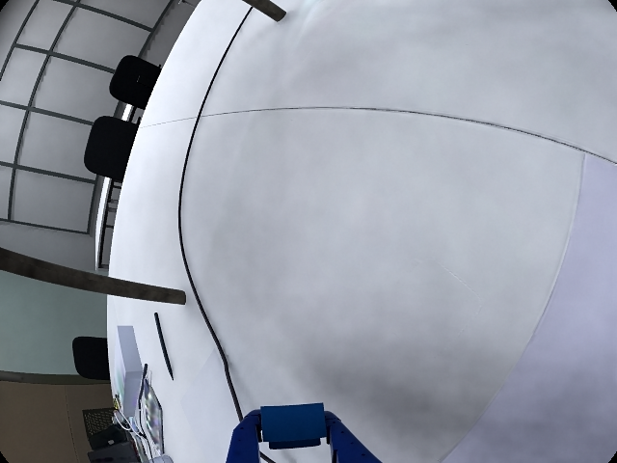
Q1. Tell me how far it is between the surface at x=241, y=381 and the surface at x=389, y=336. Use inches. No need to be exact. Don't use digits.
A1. Seven inches

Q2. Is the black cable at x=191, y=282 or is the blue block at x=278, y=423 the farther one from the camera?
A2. The black cable

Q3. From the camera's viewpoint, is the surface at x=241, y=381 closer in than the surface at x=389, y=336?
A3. No

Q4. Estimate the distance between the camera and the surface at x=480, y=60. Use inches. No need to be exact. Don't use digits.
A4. Five inches

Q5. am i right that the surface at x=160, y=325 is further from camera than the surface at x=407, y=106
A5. Yes

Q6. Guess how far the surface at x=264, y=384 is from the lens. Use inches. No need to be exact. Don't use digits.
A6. Nine inches

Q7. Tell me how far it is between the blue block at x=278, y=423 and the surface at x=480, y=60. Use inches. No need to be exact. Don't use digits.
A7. Ten inches

